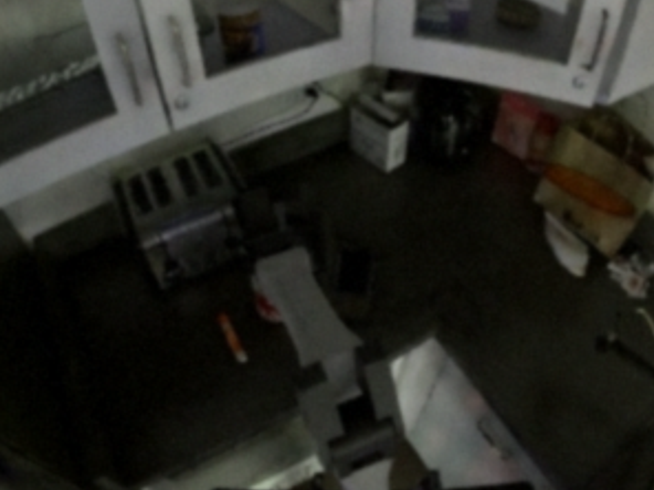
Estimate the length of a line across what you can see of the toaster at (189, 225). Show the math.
Actual size ≈ 27.8 cm
Endpoints: (163, 159), (208, 271)
Apparent size = √((208 − 163)² + (271 − 159)²) = 121 px
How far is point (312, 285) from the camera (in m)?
0.55
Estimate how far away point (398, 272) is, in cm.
107.9
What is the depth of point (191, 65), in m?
0.64
